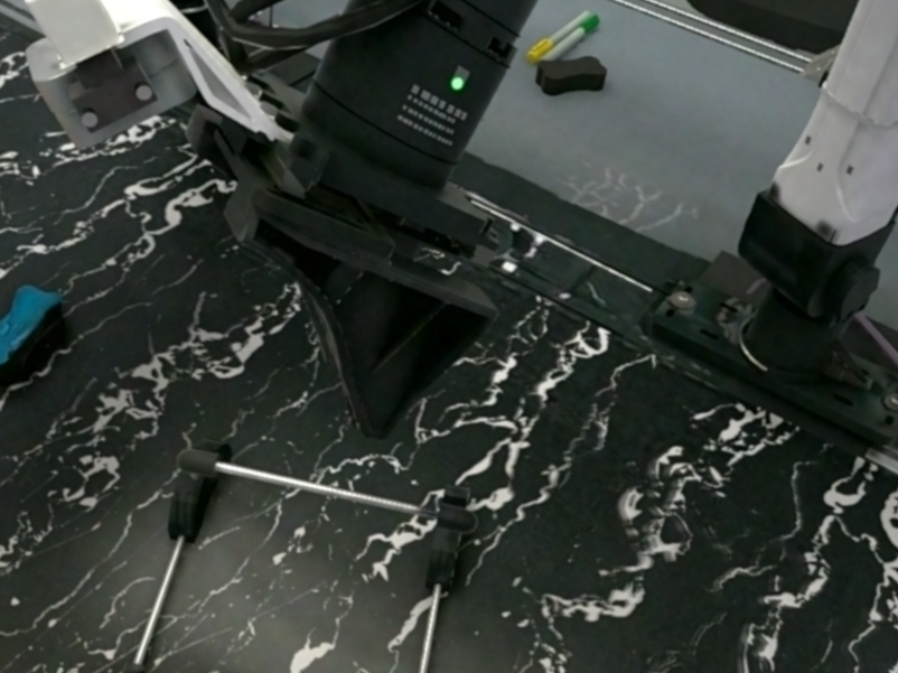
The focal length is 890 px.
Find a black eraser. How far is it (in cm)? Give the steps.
Position in the image: (585, 72)
Opposite edges: (535, 79), (606, 72)
Span in pixels = √((606 - 535)² + (79 - 72)²) = 71 px
Real span ≈ 7.3 cm
Depth = focal length × real span / span in pixels = 890 × 7.3 / 71 = 91.5 cm
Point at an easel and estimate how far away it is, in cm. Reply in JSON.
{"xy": [215, 461], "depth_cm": 42.1}
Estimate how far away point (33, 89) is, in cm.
81.9
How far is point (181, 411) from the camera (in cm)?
60.1
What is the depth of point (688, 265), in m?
0.757
